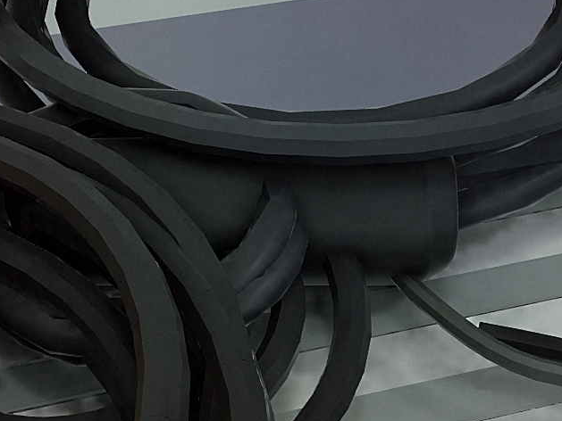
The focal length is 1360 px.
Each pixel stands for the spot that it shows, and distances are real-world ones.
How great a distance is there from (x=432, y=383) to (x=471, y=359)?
0.012 metres

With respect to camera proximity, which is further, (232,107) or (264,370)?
(232,107)

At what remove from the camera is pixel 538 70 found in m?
0.339

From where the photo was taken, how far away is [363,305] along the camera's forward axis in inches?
11.23

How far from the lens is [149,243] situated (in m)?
0.258

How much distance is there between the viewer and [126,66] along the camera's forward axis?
34.2cm

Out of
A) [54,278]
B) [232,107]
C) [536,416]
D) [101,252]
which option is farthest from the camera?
[232,107]

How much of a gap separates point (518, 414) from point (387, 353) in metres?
0.033

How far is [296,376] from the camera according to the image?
30.2cm

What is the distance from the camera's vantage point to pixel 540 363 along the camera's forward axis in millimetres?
283

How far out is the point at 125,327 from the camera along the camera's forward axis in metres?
0.262

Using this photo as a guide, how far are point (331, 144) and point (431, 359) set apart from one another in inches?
2.22

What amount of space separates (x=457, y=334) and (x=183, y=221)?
69mm

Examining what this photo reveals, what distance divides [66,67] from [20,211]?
0.037 metres

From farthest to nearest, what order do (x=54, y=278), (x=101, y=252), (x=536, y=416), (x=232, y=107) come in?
(x=232, y=107) > (x=536, y=416) > (x=54, y=278) > (x=101, y=252)

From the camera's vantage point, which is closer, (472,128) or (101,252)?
(101,252)

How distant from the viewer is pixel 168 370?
224mm

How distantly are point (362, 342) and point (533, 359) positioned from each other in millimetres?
37

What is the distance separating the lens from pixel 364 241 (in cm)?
29.6

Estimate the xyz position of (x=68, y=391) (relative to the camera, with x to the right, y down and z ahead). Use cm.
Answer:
(-4.7, 4.0, 29.9)

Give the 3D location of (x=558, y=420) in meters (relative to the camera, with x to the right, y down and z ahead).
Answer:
(0.060, 0.045, 0.292)

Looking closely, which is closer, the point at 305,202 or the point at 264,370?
the point at 264,370

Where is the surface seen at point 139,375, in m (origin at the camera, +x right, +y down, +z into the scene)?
(-0.024, 0.028, 0.227)
